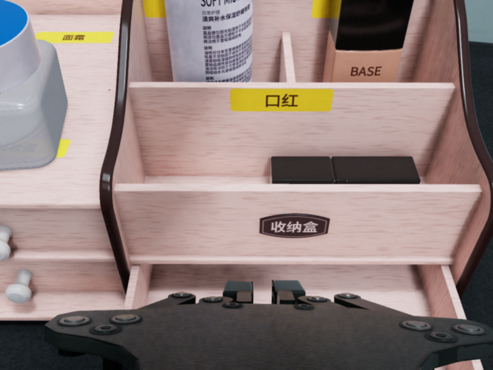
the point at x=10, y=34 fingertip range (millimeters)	147
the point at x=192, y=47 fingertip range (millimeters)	136
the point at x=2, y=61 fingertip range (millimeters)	140
